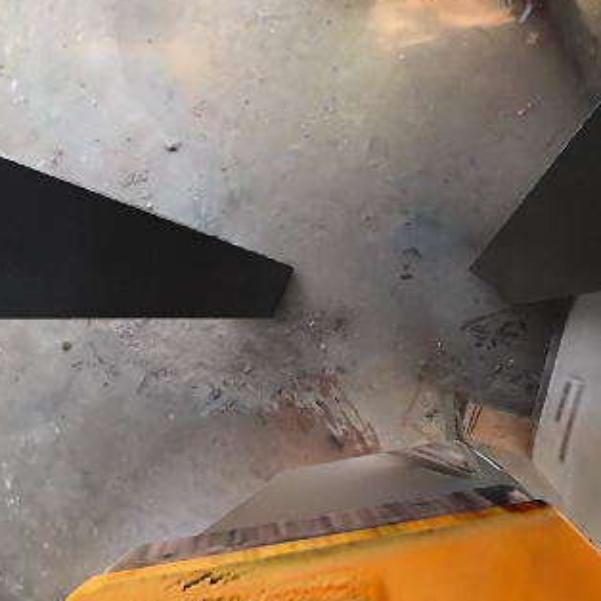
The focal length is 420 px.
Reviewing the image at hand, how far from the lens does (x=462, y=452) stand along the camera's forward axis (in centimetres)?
21.9

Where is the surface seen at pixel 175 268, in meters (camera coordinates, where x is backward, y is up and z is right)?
(-0.649, 0.037, -0.173)

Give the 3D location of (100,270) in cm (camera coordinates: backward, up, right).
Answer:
(-52.4, 2.6, -22.0)

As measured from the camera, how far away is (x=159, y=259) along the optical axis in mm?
611

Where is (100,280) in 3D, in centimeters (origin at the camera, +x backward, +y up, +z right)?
(-52.9, 1.6, -22.3)

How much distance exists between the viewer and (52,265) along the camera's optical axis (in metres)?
0.466

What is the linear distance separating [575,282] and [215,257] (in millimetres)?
542

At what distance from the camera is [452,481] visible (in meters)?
0.170

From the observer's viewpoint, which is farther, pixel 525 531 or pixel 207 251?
pixel 207 251

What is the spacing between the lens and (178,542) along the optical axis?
0.156 meters

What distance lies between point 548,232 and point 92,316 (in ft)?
1.724

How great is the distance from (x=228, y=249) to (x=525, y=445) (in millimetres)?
720

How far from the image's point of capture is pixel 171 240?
61.8 cm

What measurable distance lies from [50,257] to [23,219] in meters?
0.047

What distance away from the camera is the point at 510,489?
0.125 metres

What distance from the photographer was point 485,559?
0.099 m

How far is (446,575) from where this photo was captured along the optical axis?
0.328 ft

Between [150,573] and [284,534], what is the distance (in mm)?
46

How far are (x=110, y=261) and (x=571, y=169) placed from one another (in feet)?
1.571
